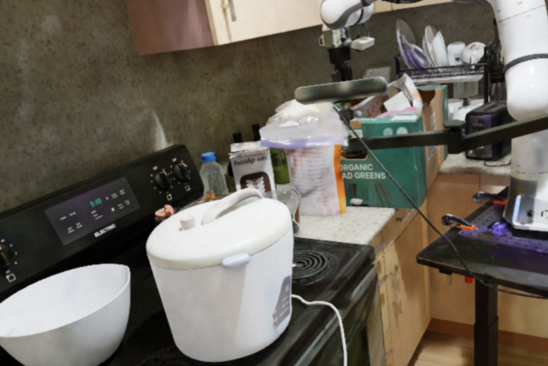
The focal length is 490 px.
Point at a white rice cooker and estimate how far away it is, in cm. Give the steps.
Position in the image: (212, 244)
Opposite edges: (208, 202), (255, 351)
Size in pixels = sqrt((255 - 208)^2 + (351 - 202)^2) = 156 px
Physical size: about 28.9 cm
Depth = focal length * physical size / size in pixels = 490 * 28.9 / 156 = 90.8 cm
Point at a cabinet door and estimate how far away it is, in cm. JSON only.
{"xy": [235, 16], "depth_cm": 125.8}
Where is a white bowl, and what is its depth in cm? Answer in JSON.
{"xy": [95, 324], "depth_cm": 90.7}
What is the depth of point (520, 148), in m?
1.251
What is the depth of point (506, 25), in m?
1.151
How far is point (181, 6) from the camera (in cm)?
127.9
